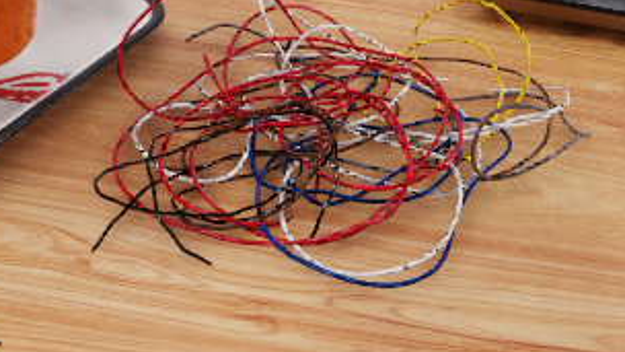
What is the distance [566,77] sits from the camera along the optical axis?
51.0 cm

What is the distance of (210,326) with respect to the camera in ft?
1.05

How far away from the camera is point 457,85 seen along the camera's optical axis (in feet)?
1.61

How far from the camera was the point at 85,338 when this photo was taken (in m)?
0.31

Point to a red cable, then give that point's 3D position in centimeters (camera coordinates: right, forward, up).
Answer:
(325, 237), at (0.6, 35.9, -2.5)

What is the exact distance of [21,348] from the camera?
30.7 cm

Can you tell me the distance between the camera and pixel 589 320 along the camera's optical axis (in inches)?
13.20

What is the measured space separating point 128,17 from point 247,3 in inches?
3.28

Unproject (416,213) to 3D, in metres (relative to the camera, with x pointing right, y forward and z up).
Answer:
(0.045, 0.387, -0.016)

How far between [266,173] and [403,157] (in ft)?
0.22

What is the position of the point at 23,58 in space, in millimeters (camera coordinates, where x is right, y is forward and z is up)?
(-144, 468, 59)

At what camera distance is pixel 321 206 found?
0.39 metres

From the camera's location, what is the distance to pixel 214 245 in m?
0.36

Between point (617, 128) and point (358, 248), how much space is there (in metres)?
0.18

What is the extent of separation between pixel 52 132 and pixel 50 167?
0.095ft
